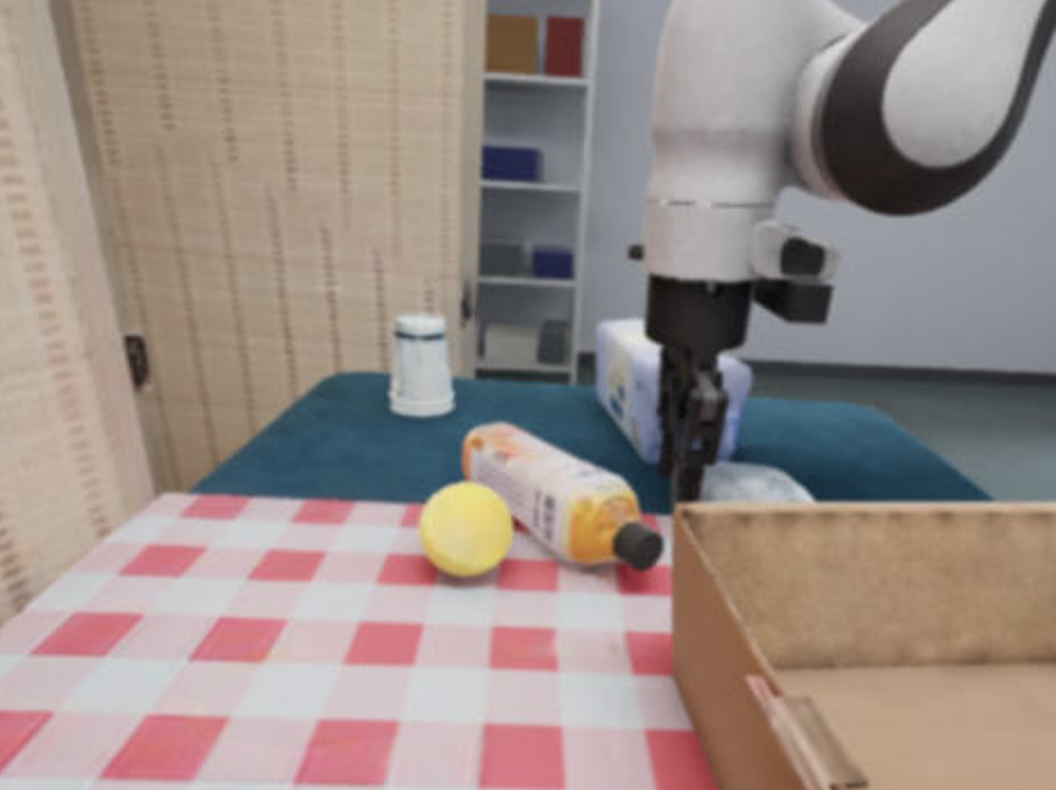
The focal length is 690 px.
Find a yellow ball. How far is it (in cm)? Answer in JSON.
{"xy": [480, 527], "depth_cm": 43.6}
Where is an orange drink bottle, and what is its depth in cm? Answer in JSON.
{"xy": [523, 480], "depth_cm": 50.8}
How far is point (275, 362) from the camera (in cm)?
99.1
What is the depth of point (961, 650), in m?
0.399
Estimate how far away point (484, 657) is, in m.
0.392
